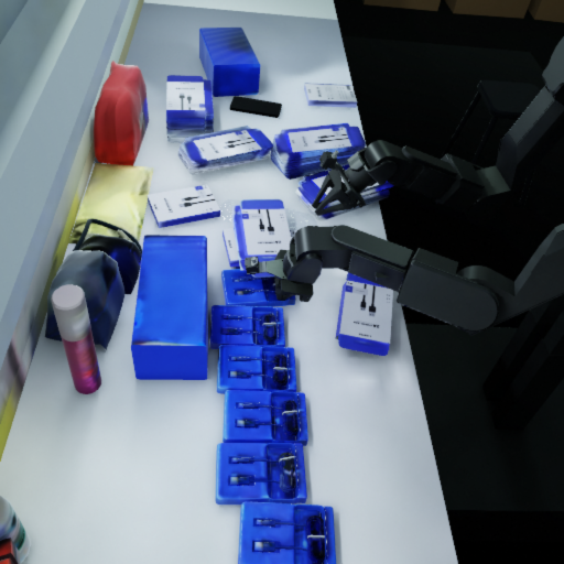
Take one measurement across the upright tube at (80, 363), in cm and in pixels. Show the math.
Real size ≈ 4.7 cm
Opposite edges: (69, 366), (97, 360)
Apparent size = √((97 - 69)² + (366 - 360)²) = 29 px
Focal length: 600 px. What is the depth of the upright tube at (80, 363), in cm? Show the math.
Depth = focal length · real size / apparent size = 600 · 4.7 / 29 = 97.2 cm
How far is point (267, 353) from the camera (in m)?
1.17
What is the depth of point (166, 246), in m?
1.20
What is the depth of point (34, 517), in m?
0.91
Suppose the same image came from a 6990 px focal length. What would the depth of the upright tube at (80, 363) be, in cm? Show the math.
Depth = focal length · real size / apparent size = 6990 · 4.7 / 29 = 1132.9 cm
